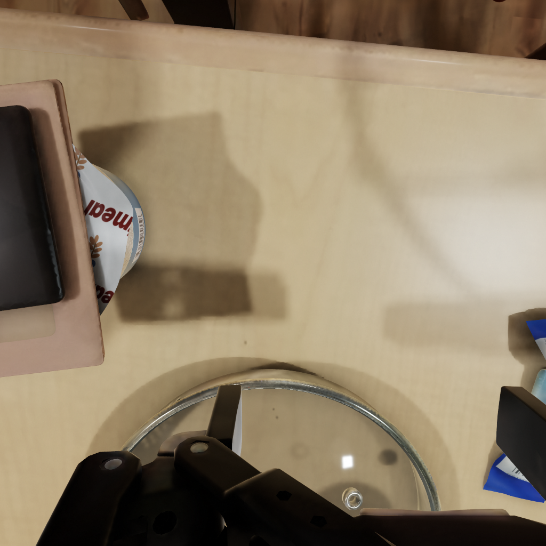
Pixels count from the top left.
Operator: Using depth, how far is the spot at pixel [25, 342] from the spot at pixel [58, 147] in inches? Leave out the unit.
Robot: 3.1
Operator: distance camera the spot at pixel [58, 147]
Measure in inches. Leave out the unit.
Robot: 6.9
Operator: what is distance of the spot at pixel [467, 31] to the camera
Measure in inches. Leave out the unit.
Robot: 38.5
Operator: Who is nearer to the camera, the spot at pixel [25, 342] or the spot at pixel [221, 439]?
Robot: spot at pixel [221, 439]
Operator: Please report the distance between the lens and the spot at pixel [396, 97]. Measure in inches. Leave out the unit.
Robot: 10.1
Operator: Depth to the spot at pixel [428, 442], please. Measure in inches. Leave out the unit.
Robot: 11.4
